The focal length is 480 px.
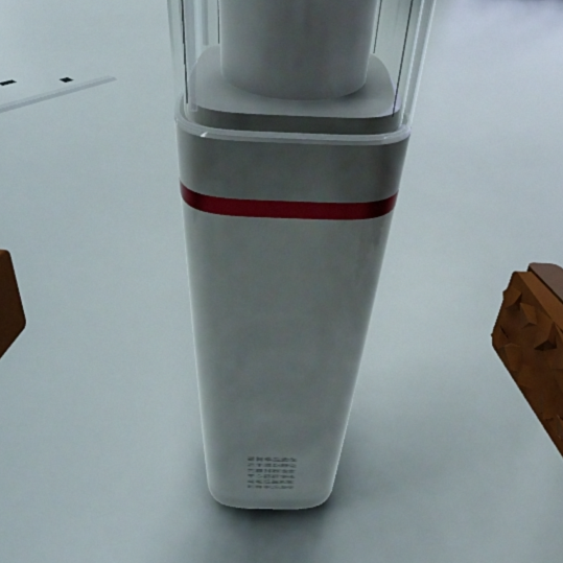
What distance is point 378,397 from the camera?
0.443 feet

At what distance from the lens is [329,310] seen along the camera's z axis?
6.8 cm

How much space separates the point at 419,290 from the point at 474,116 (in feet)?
0.552

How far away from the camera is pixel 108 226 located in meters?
0.188

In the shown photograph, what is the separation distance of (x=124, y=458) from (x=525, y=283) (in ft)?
0.327

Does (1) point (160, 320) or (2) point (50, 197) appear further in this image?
(2) point (50, 197)

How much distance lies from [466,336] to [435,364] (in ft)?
0.055

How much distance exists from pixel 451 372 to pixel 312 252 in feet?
0.324

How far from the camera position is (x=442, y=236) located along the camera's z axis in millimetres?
193

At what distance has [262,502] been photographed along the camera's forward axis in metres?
0.107

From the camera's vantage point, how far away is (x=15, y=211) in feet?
0.630

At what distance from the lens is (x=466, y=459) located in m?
0.123

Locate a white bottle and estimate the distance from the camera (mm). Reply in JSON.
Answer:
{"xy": [261, 381], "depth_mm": 78}

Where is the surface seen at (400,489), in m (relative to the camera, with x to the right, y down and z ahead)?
(0.028, 0.049, 0.116)

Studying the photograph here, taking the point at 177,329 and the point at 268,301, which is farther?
the point at 177,329

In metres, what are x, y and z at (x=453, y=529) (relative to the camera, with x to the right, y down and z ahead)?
(0.039, 0.055, 0.110)

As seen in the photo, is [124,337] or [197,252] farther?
[124,337]

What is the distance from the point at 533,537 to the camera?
110 mm
